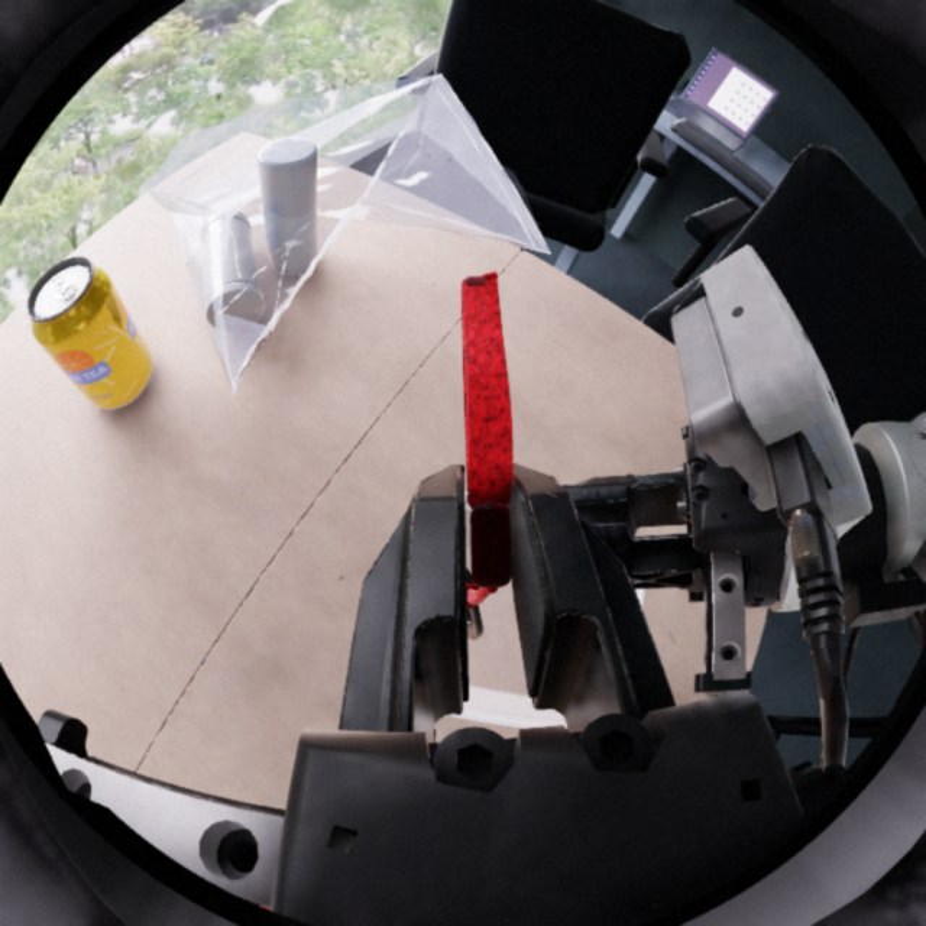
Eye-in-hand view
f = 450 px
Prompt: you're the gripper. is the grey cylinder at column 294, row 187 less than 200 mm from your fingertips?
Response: no

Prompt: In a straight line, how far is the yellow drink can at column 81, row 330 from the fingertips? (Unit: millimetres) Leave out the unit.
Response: 268

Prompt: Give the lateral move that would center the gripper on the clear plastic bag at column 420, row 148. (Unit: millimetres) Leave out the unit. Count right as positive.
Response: -36

